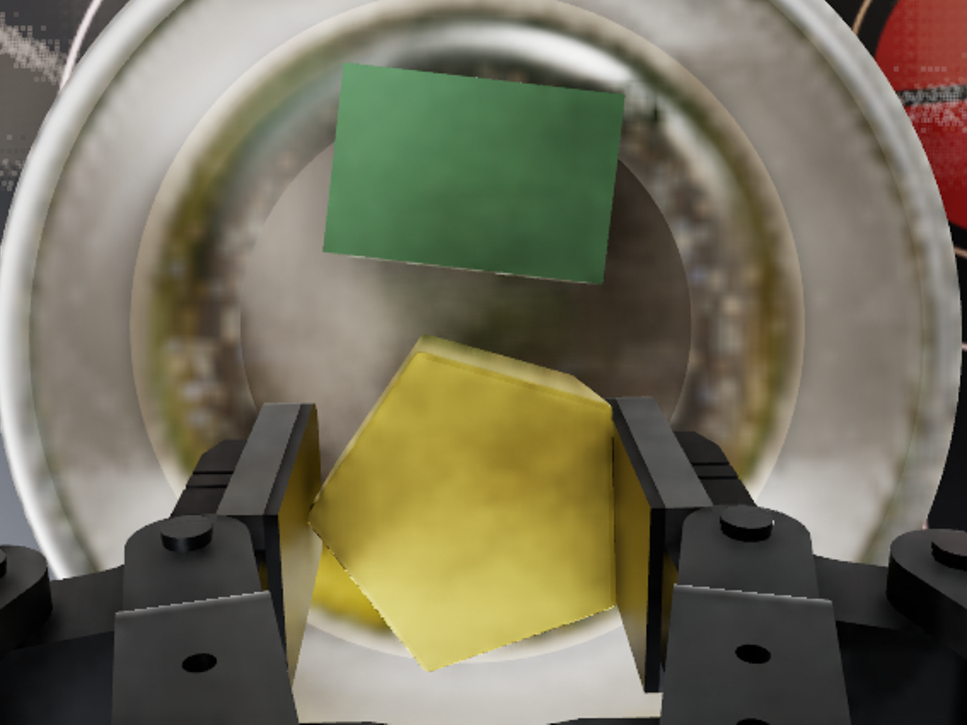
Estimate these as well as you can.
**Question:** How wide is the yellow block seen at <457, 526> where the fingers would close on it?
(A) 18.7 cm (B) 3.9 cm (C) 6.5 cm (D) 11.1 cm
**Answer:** (B) 3.9 cm

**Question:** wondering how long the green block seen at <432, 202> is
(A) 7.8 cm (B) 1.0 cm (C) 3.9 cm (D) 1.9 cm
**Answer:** (C) 3.9 cm

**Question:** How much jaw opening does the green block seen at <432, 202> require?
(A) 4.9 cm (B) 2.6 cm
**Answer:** (B) 2.6 cm

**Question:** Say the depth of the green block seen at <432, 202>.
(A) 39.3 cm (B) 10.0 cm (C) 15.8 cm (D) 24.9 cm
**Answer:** (C) 15.8 cm

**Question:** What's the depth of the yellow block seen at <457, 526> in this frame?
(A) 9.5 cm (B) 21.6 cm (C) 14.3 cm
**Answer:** (C) 14.3 cm

